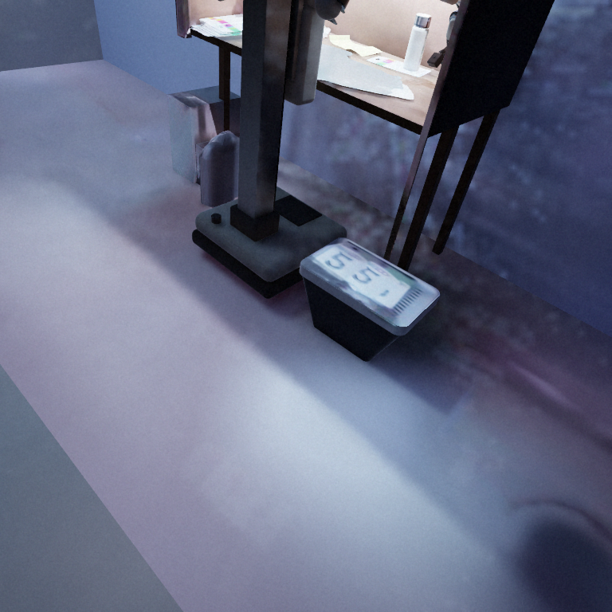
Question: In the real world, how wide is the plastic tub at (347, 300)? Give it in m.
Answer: 0.44 meters

